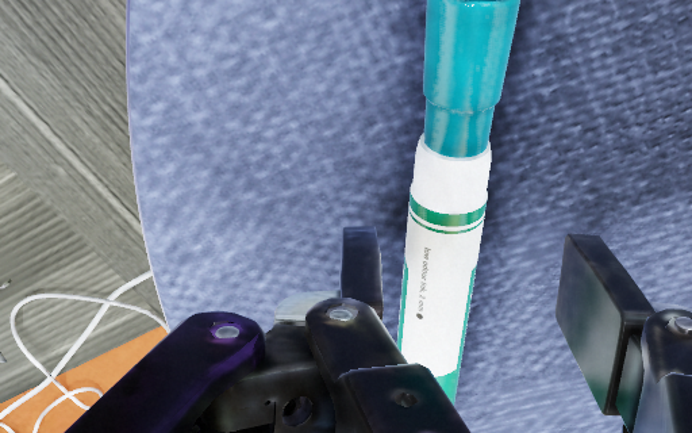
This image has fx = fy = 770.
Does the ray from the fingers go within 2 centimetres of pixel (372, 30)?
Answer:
no
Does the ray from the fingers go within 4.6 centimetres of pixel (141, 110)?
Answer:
no
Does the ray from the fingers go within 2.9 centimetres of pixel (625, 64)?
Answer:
no
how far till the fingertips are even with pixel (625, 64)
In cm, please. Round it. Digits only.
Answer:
1
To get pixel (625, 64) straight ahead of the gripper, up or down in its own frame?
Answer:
up
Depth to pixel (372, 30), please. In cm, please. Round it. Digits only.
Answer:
16
